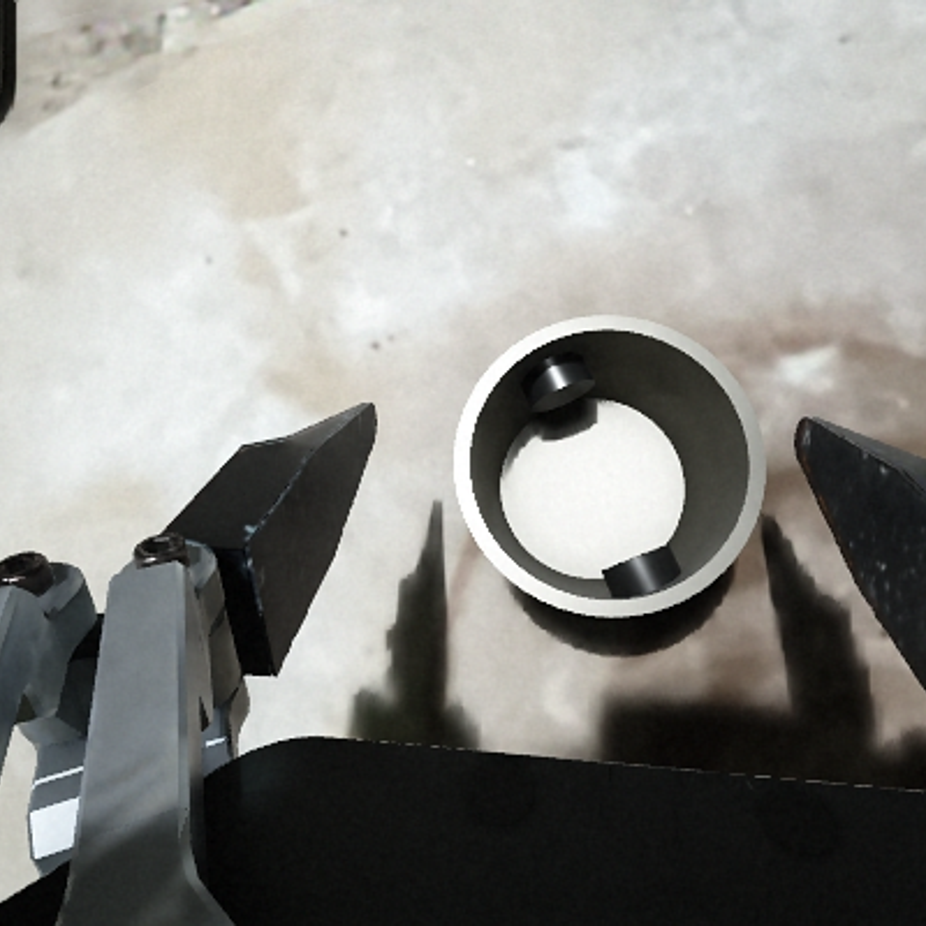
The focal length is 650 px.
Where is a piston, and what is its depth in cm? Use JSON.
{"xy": [626, 482], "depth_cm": 16.5}
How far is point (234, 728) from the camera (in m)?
0.075
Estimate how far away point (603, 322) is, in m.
0.135
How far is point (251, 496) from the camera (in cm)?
8.4
